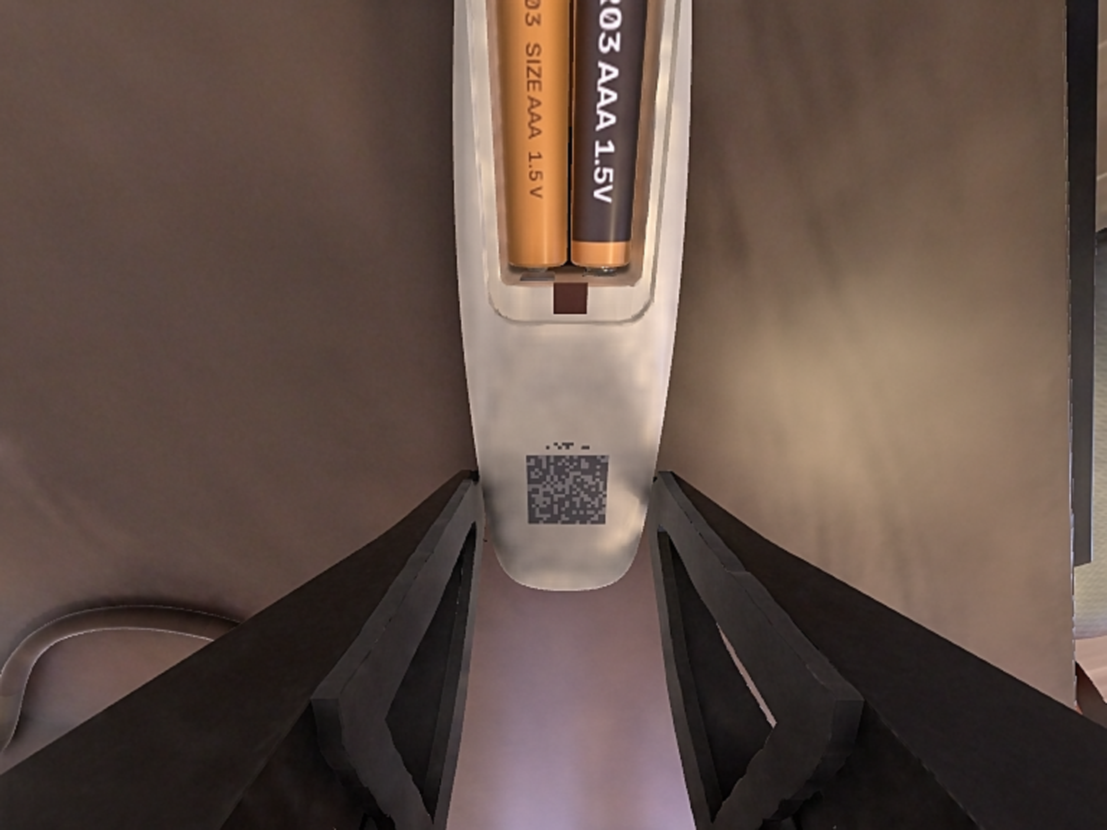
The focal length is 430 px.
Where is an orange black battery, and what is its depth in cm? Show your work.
Location: (604, 141)
Opposite edges: (572, 133), (639, 134)
Span in the image = √((639 - 572)² + (134 - 133)²) = 67 px
Actual span ≈ 1.0 cm
Depth = focal length × actual span / span in the image = 430 × 1.0 / 67 = 6.4 cm
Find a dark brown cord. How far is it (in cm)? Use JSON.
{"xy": [26, 656], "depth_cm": 15.5}
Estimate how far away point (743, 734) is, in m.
0.075
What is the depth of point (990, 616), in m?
0.147
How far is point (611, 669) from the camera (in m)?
0.163
